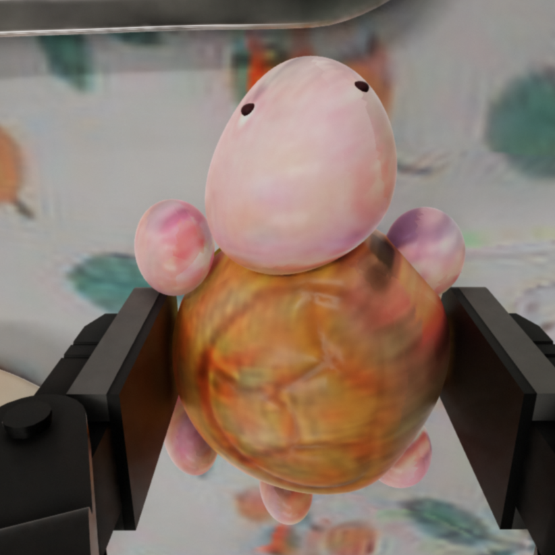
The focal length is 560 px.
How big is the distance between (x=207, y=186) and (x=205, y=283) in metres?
0.018

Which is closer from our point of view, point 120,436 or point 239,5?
point 120,436

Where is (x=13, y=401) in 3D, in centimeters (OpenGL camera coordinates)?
(-3.1, -1.5, -6.7)

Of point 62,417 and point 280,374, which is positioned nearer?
point 62,417

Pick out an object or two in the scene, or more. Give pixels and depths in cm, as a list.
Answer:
- toy turtle [326,358]: 8.4 cm

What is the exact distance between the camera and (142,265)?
0.093 meters

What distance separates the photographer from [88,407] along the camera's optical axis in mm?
71

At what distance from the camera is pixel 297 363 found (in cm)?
8.5

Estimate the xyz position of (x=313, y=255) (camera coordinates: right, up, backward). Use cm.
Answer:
(0.5, 0.3, -7.7)

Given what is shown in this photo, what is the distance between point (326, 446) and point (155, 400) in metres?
0.028

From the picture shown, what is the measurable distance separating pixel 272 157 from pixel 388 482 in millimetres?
70

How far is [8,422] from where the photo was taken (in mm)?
61

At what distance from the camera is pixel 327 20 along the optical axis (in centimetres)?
14.0

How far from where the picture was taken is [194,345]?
0.309 ft

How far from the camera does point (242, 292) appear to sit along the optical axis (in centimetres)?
8.8

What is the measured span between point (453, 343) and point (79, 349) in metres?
0.062

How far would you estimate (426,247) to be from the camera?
91 millimetres

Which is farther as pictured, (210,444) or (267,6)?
(267,6)
